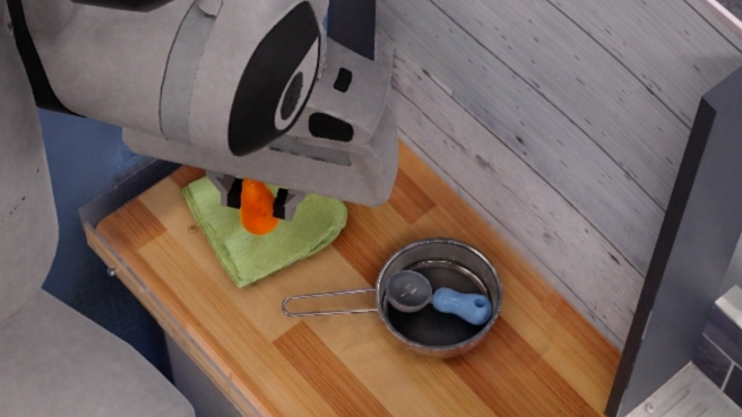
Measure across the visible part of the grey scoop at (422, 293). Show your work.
Actual size ≈ 8.3 cm
Edge pixels: (385, 287), (490, 305)
Size in the image = √((490 - 385)² + (305 - 287)²) = 107 px
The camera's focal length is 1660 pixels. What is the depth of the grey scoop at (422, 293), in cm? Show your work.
Distance from the camera = focal length · actual size / size in the image = 1660 · 8.3 / 107 = 128.8 cm
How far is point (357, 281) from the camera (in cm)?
131.1
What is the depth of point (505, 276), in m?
1.320
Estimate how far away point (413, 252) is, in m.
1.304
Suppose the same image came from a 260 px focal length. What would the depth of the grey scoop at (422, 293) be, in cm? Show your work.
Distance from the camera = focal length · actual size / size in the image = 260 · 8.3 / 107 = 20.2 cm
